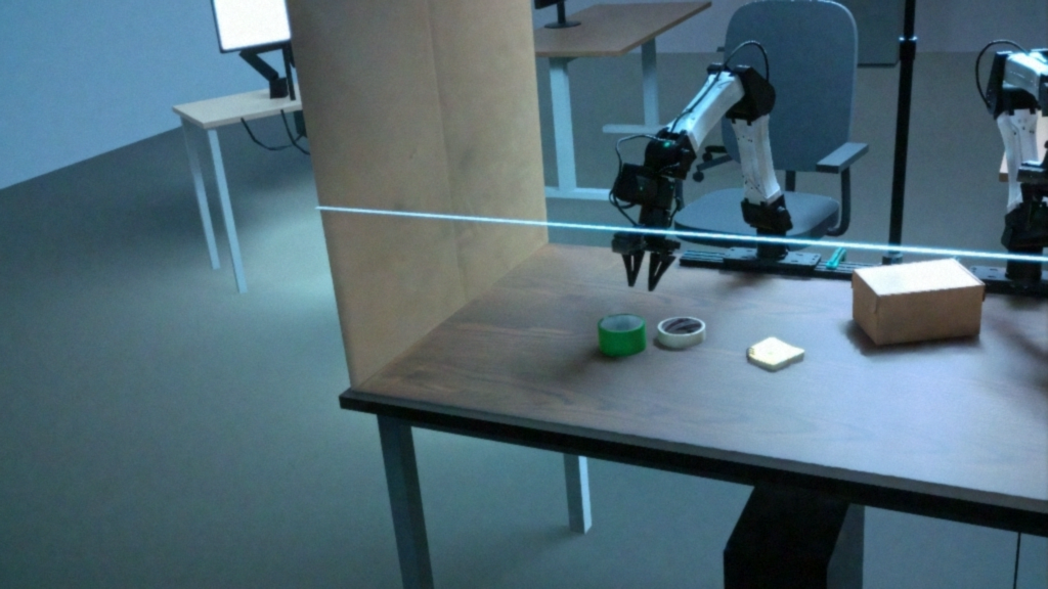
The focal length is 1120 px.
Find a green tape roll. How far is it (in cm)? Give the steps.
Position in the image: (627, 332)
Endpoints: (598, 336), (645, 333)
Size in pixels = √((645 − 598)² + (336 − 333)²) = 47 px
Physical size ≈ 8.7 cm
Depth = focal length × physical size / size in pixels = 1120 × 8.7 / 47 = 207.3 cm
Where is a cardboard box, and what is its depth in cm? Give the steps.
Position in the image: (912, 303)
Endpoints: (852, 308), (984, 294)
Size in pixels = √((984 − 852)² + (308 − 294)²) = 133 px
Physical size ≈ 23.4 cm
Depth = focal length × physical size / size in pixels = 1120 × 23.4 / 133 = 197.1 cm
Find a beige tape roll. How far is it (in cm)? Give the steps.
Position in the image: (671, 338)
Endpoints: (658, 332), (705, 332)
Size in pixels = 705 − 658 = 47 px
Physical size ≈ 8.7 cm
Depth = focal length × physical size / size in pixels = 1120 × 8.7 / 47 = 207.3 cm
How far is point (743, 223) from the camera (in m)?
3.586
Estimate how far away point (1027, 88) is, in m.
2.040
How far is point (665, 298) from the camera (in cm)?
232.1
